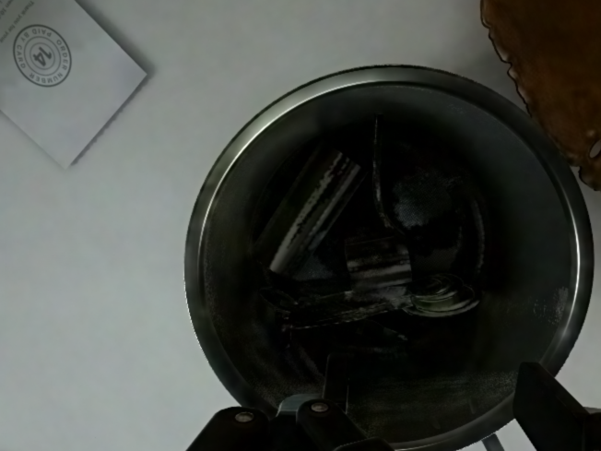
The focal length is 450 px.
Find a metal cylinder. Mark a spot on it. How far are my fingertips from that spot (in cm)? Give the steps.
Where the fingertips would meet: pixel (428, 375), depth ≈ 16.8 cm
Metal cylinder: pixel (320, 193), depth ≈ 24.9 cm
Ahead = object depth − fingertip depth = 24.9 − 16.8 = 8.1 cm
Right of the fingertips ≈ -4.7 cm
Down from the fingertips ≈ -8.6 cm
Distance = √(ahead² + right² + down²) = √(8.1² + (-4.7)² + (-8.6)²) = 12.7 cm
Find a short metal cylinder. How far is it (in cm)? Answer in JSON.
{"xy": [394, 268], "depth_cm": 26.5}
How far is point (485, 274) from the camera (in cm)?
29.2
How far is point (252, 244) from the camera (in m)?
0.275
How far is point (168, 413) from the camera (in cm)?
32.6
